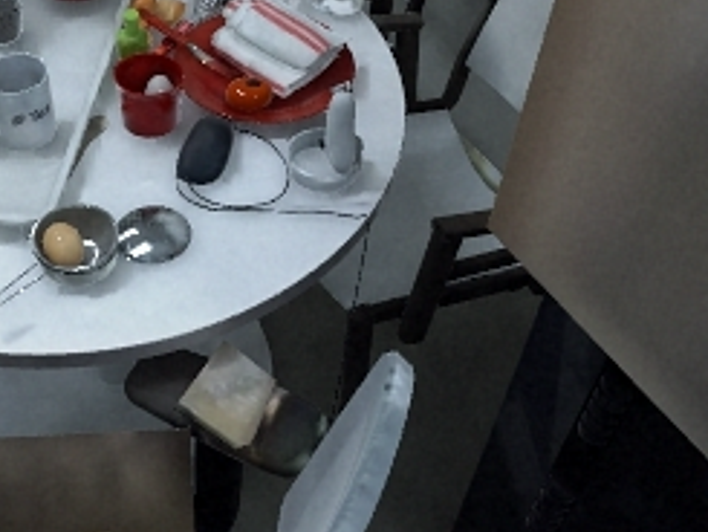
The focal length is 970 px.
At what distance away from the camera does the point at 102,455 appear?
3.362 feet

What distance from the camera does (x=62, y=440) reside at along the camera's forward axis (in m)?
1.015

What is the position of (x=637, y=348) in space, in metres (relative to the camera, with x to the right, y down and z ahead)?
(0.223, 0.063, 0.810)

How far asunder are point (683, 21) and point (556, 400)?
0.568m

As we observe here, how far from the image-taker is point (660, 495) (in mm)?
1021

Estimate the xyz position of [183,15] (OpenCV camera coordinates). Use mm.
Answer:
(-262, -382, 1433)

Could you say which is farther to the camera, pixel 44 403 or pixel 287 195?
pixel 44 403

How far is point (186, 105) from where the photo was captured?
1302mm

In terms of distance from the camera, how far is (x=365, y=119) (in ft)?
4.326

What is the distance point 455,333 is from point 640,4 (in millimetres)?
1392

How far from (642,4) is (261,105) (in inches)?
27.19

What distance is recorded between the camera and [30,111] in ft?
3.814

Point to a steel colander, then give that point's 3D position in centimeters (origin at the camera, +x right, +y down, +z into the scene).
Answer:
[85,218], at (-32.1, -5.7, 112.0)

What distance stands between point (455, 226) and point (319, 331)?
2.242 feet

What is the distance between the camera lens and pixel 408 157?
1801 mm

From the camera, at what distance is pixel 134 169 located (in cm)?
121.3

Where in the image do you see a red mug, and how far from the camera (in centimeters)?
(137, 119), 122.5 centimeters

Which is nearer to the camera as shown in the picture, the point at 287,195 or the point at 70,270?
the point at 70,270
